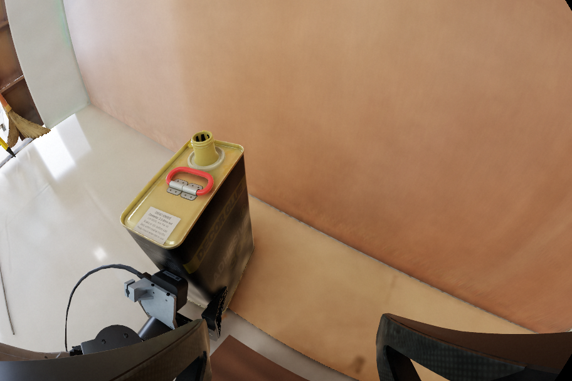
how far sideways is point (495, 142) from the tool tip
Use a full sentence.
The side-to-side move that centers the gripper on point (495, 142) is 261 millimeters to the right.
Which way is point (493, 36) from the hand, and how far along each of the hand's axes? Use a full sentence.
The move that takes the tool tip to point (493, 36), in its own frame, is 219 millimeters to the right, 200 millimeters up and 78 millimeters forward.
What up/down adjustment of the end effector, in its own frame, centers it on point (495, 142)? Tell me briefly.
Move 94 millimeters up.
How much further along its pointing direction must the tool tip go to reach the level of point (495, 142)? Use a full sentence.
Ignoring sideways offset, point (495, 142) is ahead of the fingertips along the approach axis by 133 millimeters.
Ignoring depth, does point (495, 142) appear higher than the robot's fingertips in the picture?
Yes.
